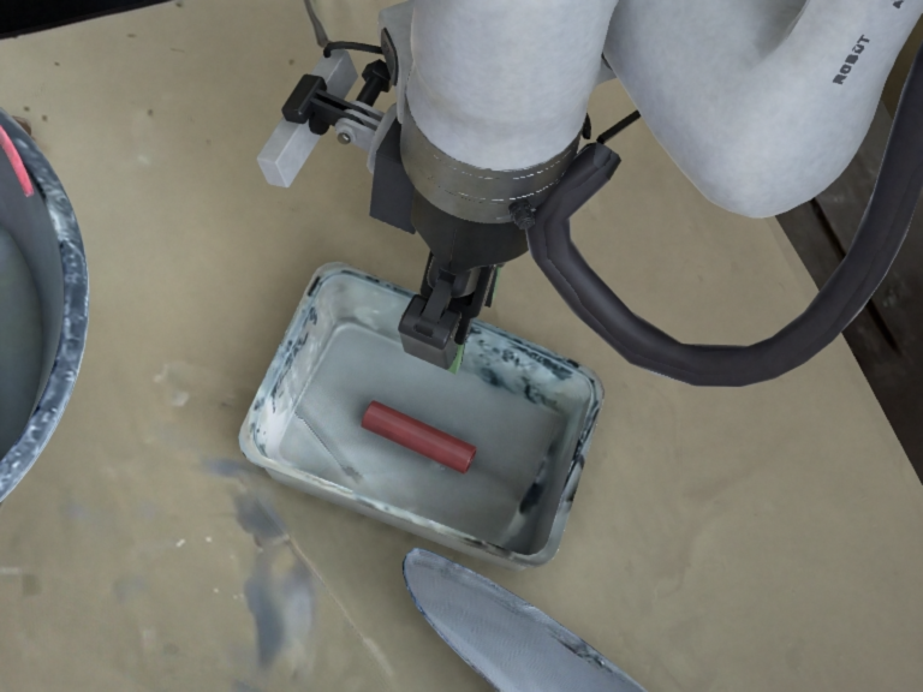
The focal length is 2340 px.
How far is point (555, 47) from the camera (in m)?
1.032
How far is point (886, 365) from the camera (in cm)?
167.9
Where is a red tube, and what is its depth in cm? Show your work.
Position in the image: (440, 443)
Edges: (365, 412), (472, 461)
Apparent span = √((472 − 365)² + (461 − 412)²) = 118 px
True span ≈ 6.7 cm
Distance from the camera = focal length × true span ÷ apparent span = 2340 × 6.7 ÷ 118 = 132.9 cm
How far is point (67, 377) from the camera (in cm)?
114.9
